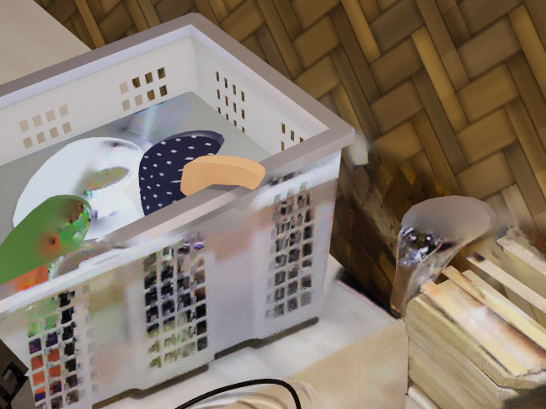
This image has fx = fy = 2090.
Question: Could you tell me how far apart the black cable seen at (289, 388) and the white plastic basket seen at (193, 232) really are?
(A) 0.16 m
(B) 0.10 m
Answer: A

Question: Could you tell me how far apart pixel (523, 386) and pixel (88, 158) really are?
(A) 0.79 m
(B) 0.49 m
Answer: B

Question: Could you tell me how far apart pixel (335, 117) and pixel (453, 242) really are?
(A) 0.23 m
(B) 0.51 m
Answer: A

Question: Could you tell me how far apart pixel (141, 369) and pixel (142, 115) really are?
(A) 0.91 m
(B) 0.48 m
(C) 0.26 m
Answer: C

